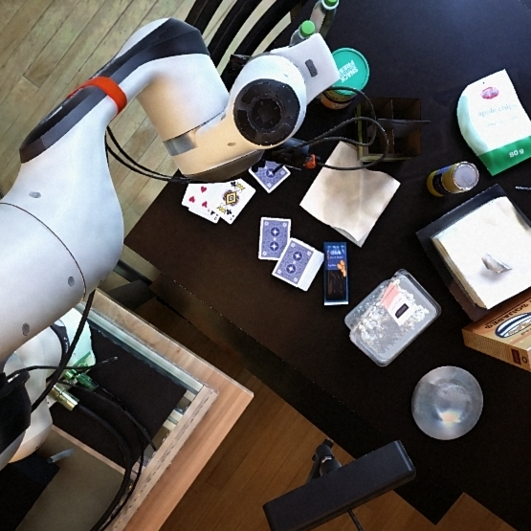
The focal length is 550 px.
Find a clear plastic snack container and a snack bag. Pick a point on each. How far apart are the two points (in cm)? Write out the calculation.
Clear plastic snack container: at (407, 309), depth ≈ 115.5 cm
Snack bag: at (516, 141), depth ≈ 121.0 cm
Gap in the image plane ≈ 44.1 cm
Depth gap = 121.0 - 115.5 = 5.5 cm
Distance = √(gap in the image plane² + depth gap²) = √(44.1² + 5.5²) = 44.4 cm
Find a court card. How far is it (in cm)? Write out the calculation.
Position in the image: (224, 201)
Edges: (218, 215), (243, 181)
Apparent span = √((243 - 218)² + (215 - 181)²) = 42 px
True span ≈ 9.0 cm
Distance = focal length · true span / apparent span = 550 · 9.0 / 42 = 117.9 cm
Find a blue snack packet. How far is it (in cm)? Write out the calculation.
Position in the image: (337, 273)
Edges: (334, 242), (336, 304)
Apparent span = √((336 - 334)² + (304 - 242)²) = 62 px
True span ≈ 13.4 cm
Distance = focal length · true span / apparent span = 550 · 13.4 / 62 = 118.9 cm
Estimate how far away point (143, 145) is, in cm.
185.0
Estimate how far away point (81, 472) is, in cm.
117.8
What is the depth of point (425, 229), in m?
1.184
